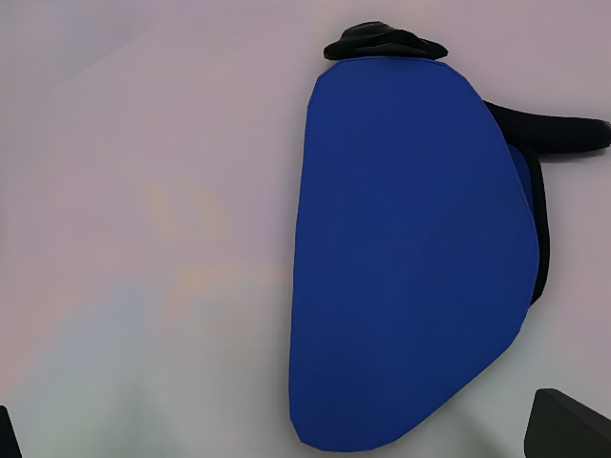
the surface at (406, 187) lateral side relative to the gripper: right
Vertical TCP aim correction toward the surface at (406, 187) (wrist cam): up
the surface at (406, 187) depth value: 15.4 centimeters
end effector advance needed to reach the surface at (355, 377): 5.2 centimeters
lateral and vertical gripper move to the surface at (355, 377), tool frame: 2.1 centimeters right; 3.5 centimeters down
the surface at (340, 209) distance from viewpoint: 15.9 centimeters
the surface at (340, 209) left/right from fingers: 1.7 centimeters right
